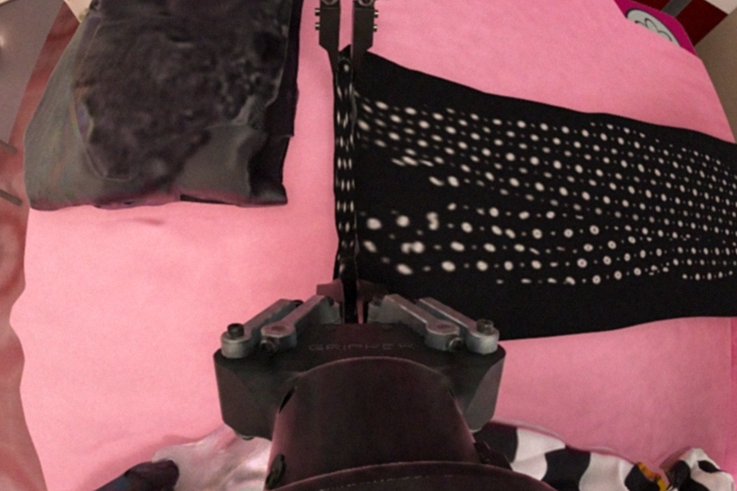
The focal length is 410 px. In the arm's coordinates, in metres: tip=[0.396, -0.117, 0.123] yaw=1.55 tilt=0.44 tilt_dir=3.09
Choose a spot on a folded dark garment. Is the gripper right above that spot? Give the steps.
Folded dark garment: pixel (194, 171)
Spot straight below the gripper: (343, 293)
Gap right in the image ≈ -0.104 m
Gap up in the image ≈ 0.082 m
Image right, in the arm's axes = (cos(yaw), sin(yaw)) = (cos(1.55), sin(1.55)) = (0.021, 1.000)
Image up, in the arm's axes = (-sin(yaw), cos(yaw)) = (-1.000, 0.021)
Move = gap right × image right + gap up × image up = -0.104 × (0.021, 1.000) + 0.082 × (-1.000, 0.021) = (-0.084, -0.102) m
New position = tip + move = (0.396, -0.117) + (-0.084, -0.102) = (0.312, -0.219) m
Length of the move = √((-0.084)² + (-0.102)²) = 0.132 m
Lined up (within 0.02 m)? 0.132 ≥ 0.02, so no
